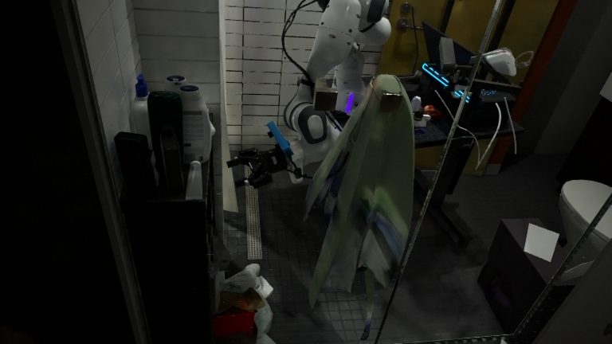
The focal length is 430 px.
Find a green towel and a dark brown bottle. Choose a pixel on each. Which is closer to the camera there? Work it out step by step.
Green towel: pixel (365, 197), depth ~ 129.6 cm
Dark brown bottle: pixel (170, 147), depth ~ 100.5 cm
Depths: 100.5 < 129.6
Closer: dark brown bottle
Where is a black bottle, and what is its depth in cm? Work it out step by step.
Position in the image: (136, 177)
Edges: (129, 132), (140, 189)
Apparent size = sqrt((140 - 129)**2 + (189 - 132)**2) = 58 px
Physical size ~ 14.6 cm
Distance = focal length * physical size / apparent size = 430 * 14.6 / 58 = 108.2 cm
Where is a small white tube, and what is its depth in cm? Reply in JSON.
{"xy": [194, 179], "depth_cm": 110.6}
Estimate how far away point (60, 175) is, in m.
1.51
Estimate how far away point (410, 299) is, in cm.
205.2
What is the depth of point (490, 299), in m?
2.06
